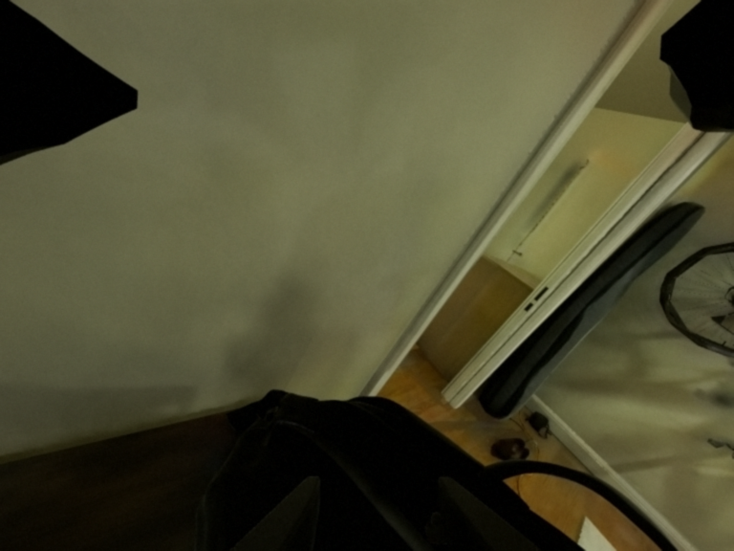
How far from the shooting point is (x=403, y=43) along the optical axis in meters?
0.272

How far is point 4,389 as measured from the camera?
0.901ft

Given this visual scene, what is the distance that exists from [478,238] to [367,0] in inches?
18.47

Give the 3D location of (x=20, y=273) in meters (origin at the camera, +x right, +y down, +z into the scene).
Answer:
(-0.301, -0.002, 0.225)

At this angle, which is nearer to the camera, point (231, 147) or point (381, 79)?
point (231, 147)

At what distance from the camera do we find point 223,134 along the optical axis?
24.0cm

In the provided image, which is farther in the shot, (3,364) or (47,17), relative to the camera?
(3,364)

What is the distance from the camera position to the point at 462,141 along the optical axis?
1.309 feet

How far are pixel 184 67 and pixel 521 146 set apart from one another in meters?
0.530

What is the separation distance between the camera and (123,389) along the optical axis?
0.351 m

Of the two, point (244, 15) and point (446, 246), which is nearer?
point (244, 15)

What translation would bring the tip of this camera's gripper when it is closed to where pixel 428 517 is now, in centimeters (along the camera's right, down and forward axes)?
(2.1, 2.6, 2.0)

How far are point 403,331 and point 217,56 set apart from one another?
0.648 meters

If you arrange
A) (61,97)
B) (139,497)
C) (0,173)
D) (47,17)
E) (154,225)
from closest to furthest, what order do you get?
1. (61,97)
2. (47,17)
3. (0,173)
4. (154,225)
5. (139,497)

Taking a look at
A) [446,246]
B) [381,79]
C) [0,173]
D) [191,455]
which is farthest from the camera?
[446,246]

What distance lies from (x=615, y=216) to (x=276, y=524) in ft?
6.265

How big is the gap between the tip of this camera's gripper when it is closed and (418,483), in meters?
0.038

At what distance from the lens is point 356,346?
622 millimetres

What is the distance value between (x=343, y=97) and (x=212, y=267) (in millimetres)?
243

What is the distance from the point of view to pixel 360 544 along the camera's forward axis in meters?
0.128

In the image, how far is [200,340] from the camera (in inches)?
14.43

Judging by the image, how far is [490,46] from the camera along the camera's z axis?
12.85 inches

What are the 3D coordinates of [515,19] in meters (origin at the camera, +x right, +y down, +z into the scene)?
(0.185, -0.318, 0.323)

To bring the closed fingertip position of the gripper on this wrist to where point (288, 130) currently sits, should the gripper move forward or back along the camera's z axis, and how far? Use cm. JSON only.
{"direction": "forward", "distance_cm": 17.7}

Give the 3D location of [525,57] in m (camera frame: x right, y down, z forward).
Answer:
(0.224, -0.308, 0.368)

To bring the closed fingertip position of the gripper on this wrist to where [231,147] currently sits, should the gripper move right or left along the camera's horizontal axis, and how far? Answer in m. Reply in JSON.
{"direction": "left", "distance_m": 0.134}

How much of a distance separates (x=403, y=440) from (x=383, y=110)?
32.6 cm
